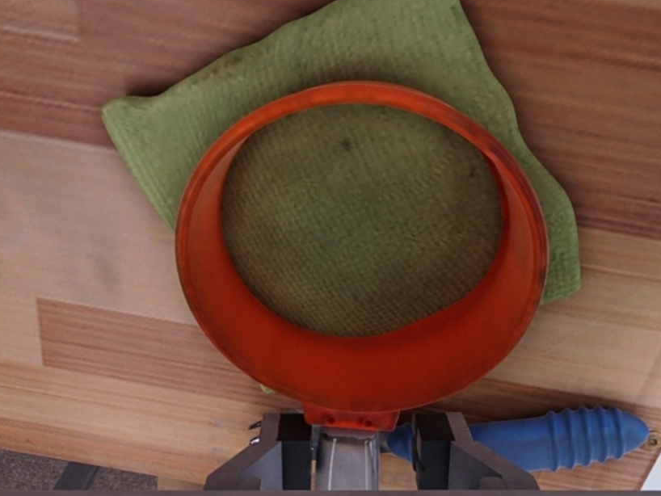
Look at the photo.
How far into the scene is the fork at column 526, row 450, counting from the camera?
about 197 millimetres

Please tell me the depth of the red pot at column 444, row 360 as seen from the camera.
about 172 millimetres

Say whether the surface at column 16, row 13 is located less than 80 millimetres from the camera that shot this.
nope

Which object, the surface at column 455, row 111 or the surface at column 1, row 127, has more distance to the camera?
the surface at column 1, row 127

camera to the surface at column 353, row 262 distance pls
about 173 millimetres

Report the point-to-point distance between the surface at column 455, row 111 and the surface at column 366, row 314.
about 74 millimetres

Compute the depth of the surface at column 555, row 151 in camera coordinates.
about 166 millimetres

